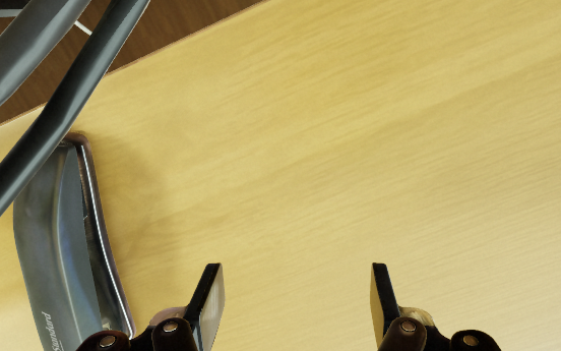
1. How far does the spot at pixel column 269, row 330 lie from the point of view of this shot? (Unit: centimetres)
Estimated at 34.3 centimetres.
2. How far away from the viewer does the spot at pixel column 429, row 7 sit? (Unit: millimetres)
Close to 245 millimetres.
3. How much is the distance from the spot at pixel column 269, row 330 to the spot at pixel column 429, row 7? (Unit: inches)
About 10.7 inches apart.
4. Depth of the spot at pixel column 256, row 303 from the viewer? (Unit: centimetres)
Somewhere near 33.5 centimetres.
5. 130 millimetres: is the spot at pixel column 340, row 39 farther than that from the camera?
Yes.
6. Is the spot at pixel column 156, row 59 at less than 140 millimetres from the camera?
No.
